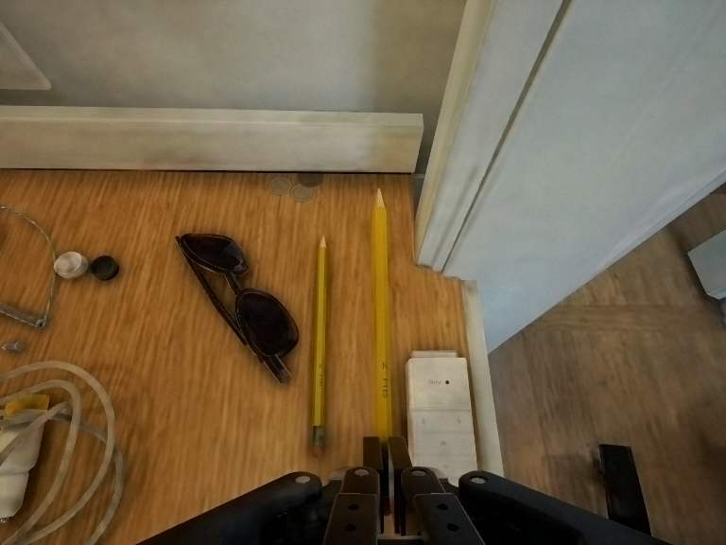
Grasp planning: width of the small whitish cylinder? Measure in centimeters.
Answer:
Approximately 2.2 cm.
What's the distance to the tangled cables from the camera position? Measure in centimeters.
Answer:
Approximately 25.0 cm.
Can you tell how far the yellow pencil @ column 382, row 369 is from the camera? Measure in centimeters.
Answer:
Approximately 18.1 cm.
